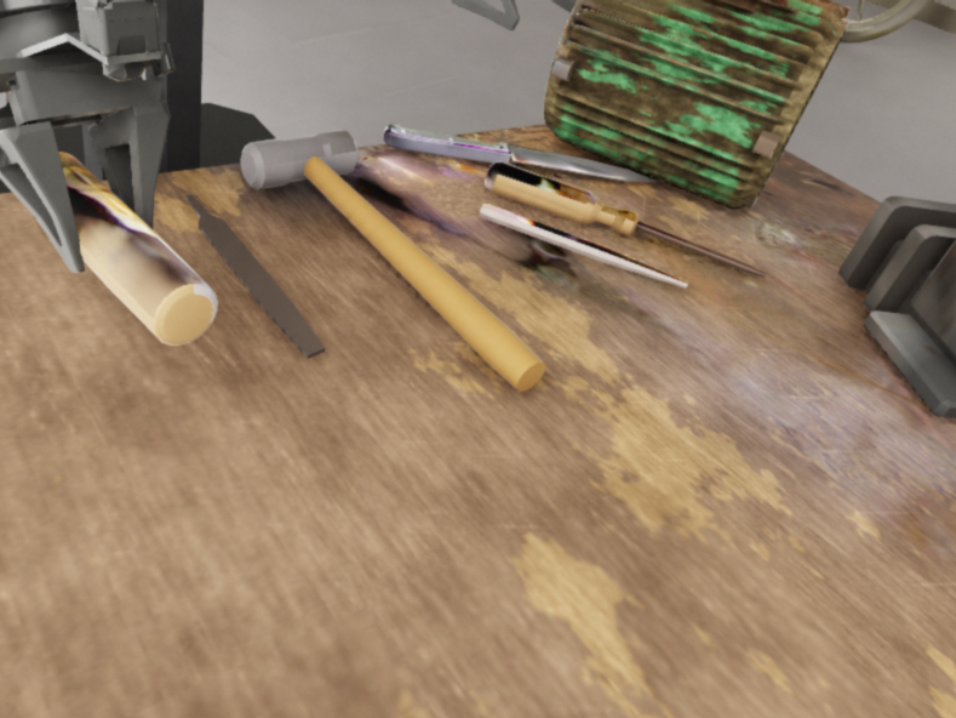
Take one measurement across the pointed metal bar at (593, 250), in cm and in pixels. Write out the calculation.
Real size ~ 17.5 cm
Edges: (481, 209), (687, 285)
Size in the image = sqrt((687 - 481)**2 + (285 - 209)**2) = 220 px
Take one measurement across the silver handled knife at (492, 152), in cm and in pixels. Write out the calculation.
Real size ~ 26.7 cm
Edges: (383, 134), (656, 180)
Size in the image = sqrt((656 - 383)**2 + (180 - 134)**2) = 277 px
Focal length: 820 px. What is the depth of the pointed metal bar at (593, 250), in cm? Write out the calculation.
Depth = focal length * real size / size in the image = 820 * 17.5 / 220 = 65.2 cm
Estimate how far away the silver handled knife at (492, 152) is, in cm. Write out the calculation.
Depth = focal length * real size / size in the image = 820 * 26.7 / 277 = 79.0 cm
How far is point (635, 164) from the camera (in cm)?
76.5
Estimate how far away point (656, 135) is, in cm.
72.2
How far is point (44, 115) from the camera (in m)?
0.381
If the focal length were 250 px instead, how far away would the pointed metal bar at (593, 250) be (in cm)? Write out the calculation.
Depth = focal length * real size / size in the image = 250 * 17.5 / 220 = 19.9 cm
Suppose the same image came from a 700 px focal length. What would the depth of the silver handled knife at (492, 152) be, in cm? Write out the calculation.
Depth = focal length * real size / size in the image = 700 * 26.7 / 277 = 67.5 cm
